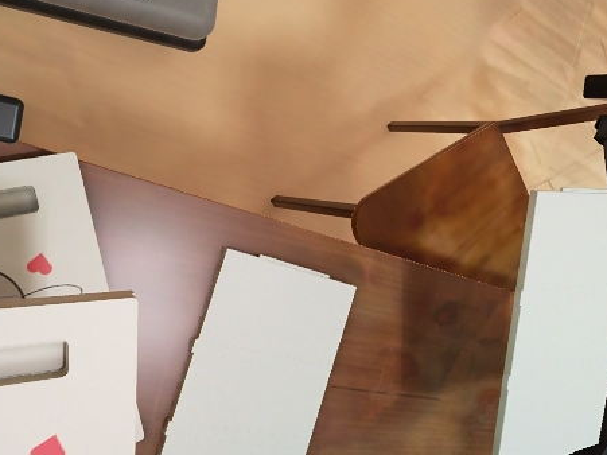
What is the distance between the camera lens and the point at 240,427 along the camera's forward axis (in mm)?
614

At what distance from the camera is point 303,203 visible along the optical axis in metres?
1.27

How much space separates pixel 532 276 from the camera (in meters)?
0.53

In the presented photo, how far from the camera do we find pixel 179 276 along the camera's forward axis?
580 millimetres

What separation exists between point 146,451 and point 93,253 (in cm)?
20.7

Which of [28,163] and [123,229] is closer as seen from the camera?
[28,163]

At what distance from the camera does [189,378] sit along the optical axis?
58.3cm

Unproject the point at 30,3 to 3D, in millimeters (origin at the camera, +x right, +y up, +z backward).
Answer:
(-480, 396, -1064)

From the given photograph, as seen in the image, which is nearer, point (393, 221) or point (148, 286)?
point (148, 286)

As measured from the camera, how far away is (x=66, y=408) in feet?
1.14

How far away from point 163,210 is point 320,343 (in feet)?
0.75

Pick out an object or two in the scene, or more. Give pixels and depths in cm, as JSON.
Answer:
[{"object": "white panel", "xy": [555, 286], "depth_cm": 54.6}]

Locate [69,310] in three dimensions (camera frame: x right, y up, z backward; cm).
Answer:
(-13.1, -4.7, -33.6)

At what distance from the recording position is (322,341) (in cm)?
65.1

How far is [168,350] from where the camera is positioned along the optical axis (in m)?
0.58

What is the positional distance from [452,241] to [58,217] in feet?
2.61

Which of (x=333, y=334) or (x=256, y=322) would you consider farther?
(x=333, y=334)

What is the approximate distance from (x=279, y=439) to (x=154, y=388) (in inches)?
5.99
